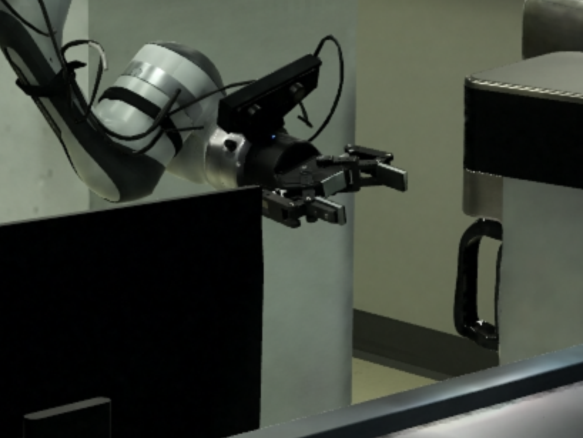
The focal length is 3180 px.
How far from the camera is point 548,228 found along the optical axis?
9.956 feet

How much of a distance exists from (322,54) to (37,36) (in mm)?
849

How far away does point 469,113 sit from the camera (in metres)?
3.066

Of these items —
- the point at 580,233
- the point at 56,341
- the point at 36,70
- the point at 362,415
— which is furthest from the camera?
the point at 36,70

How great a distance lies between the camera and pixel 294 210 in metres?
3.231

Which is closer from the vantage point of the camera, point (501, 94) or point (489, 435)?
point (489, 435)

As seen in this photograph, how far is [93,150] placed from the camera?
3290 millimetres

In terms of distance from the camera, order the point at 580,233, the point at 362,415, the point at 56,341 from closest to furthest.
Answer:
1. the point at 362,415
2. the point at 56,341
3. the point at 580,233

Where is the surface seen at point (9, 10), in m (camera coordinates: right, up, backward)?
(-0.287, 0.211, -3.227)

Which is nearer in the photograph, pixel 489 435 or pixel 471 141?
pixel 489 435

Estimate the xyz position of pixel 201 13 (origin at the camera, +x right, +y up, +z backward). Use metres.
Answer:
(-0.110, 0.250, -3.874)

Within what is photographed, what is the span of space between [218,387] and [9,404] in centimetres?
21.7

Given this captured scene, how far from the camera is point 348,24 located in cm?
404.7

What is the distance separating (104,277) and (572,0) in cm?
220.3

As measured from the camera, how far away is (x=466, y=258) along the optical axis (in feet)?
10.512

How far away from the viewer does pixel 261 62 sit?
3955 millimetres

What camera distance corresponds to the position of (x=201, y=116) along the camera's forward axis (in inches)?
132.31

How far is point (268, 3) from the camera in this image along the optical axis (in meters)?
3.947

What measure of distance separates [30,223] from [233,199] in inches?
7.75

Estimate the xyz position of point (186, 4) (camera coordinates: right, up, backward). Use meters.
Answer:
(-0.128, 0.259, -3.854)

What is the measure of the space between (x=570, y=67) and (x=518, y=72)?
5.9cm

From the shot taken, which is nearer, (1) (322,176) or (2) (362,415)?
(2) (362,415)

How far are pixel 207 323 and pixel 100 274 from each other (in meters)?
0.108
